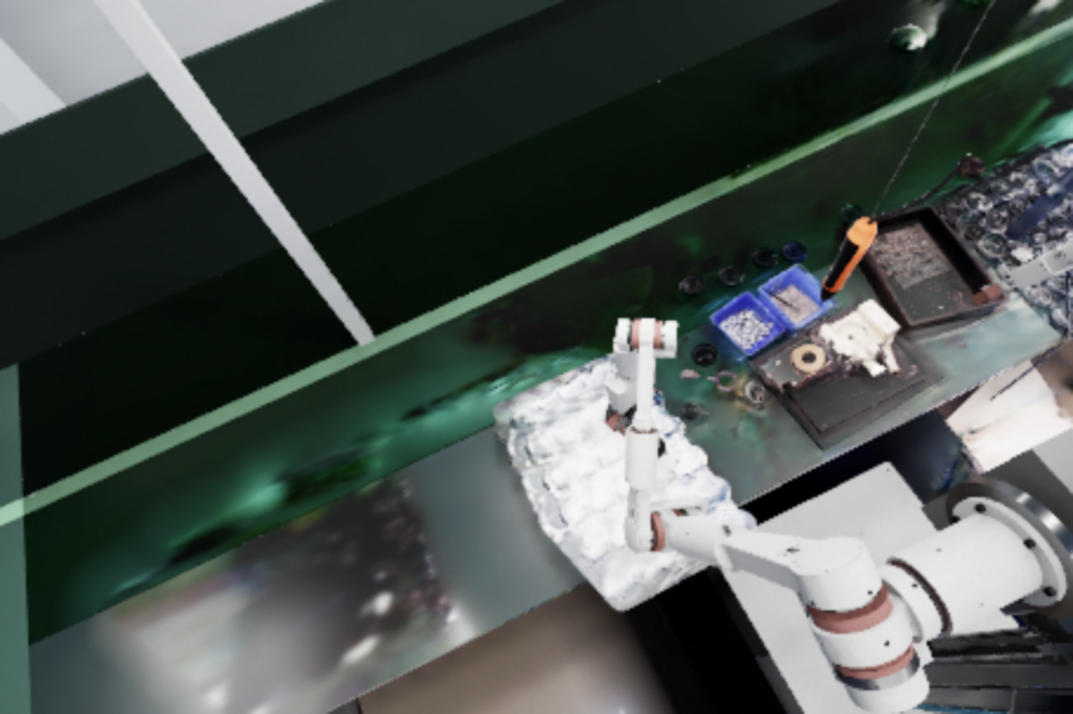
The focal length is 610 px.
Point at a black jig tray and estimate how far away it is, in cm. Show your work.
Location: (845, 371)
Endpoints: (784, 407), (900, 336)
Apparent size = √((900 − 784)² + (407 − 336)²) = 136 px
Physical size ≈ 33.5 cm
Distance = focal length × physical size / apparent size = 610 × 33.5 / 136 = 150.3 cm
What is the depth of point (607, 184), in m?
1.791
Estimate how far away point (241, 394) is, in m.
1.643
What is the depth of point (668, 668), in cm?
147.9
